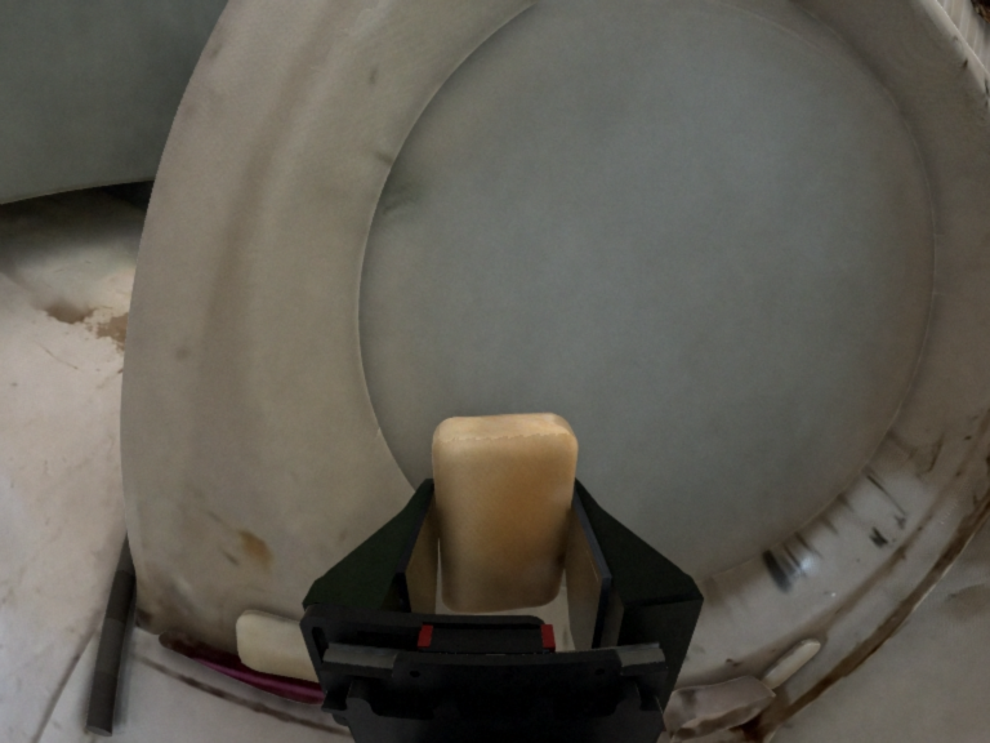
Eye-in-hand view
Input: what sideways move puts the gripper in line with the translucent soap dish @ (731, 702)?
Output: right 6.9 inches
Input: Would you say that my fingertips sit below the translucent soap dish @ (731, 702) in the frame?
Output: no
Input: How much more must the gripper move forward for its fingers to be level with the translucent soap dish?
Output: 0.9 inches
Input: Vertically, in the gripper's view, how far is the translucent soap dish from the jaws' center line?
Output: down 8.1 inches
